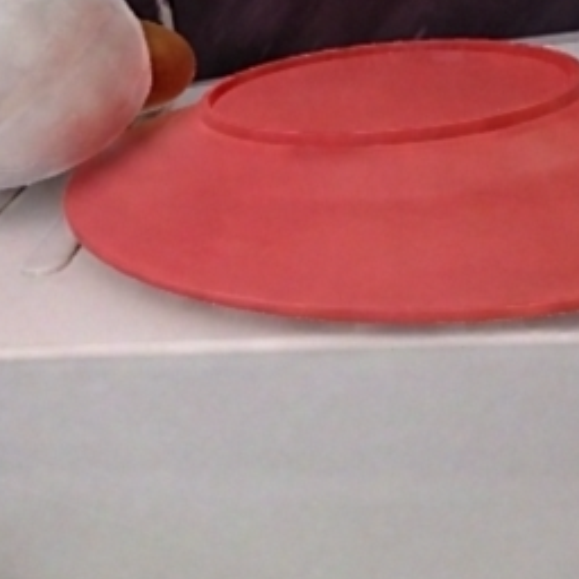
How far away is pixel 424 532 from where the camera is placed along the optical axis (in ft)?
0.257

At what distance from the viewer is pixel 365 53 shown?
125 millimetres

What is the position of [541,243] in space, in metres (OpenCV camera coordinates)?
(0.023, -0.006, 0.070)

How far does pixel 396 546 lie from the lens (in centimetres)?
8.0

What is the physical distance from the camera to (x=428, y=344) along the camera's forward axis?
0.067 metres

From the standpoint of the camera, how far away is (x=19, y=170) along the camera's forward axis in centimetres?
9.7

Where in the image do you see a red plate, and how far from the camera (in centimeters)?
[464,143], 7.9 centimeters

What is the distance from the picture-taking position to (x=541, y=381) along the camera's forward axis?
0.227 ft

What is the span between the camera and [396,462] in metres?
0.074

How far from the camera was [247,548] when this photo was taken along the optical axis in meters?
0.081

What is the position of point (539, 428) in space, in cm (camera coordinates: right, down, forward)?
(2.1, 1.1, 7.2)

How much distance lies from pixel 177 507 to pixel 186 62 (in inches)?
3.57
